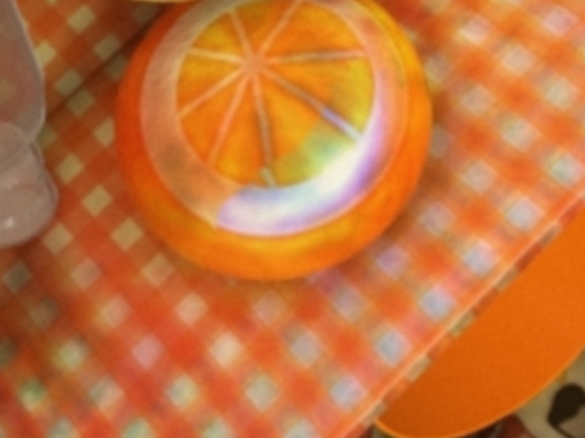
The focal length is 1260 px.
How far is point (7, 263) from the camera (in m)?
0.248
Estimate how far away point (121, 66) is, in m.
0.263
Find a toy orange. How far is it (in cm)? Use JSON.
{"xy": [219, 138], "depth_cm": 20.1}
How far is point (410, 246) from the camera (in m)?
0.219
